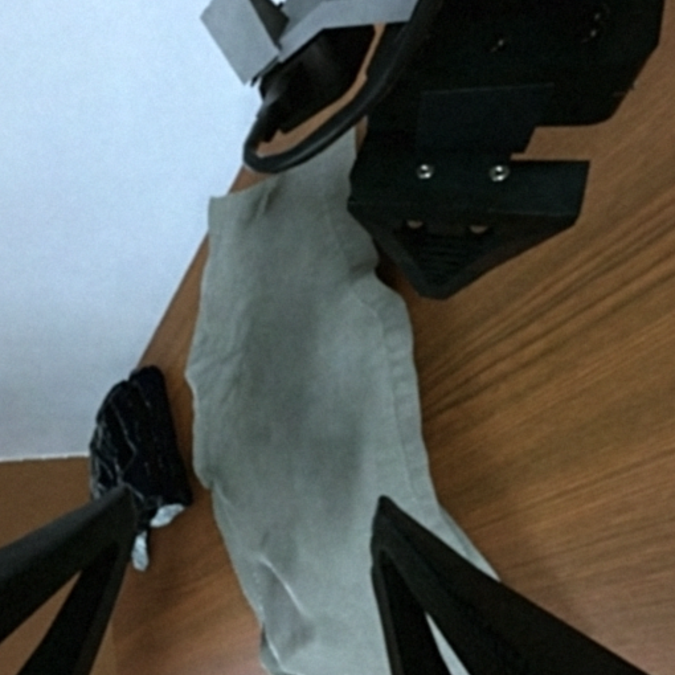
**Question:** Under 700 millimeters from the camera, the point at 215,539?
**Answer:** yes

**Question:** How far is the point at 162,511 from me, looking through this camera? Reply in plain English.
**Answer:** 354 millimeters or so.

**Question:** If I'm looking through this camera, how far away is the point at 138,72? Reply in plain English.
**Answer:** About 339 millimeters.

